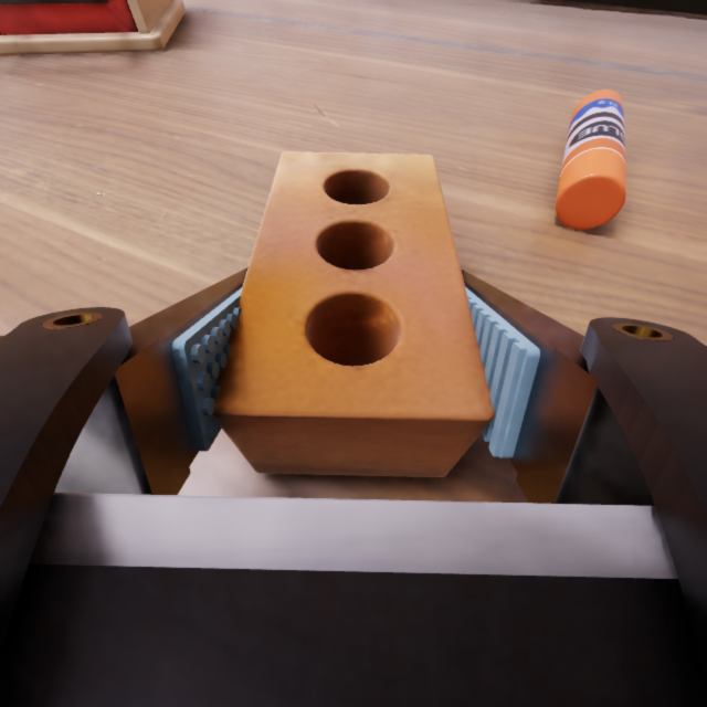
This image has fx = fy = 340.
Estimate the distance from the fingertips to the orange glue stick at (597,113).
179 mm
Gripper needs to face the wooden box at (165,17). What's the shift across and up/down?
left: 190 mm and up: 193 mm
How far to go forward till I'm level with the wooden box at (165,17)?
332 mm
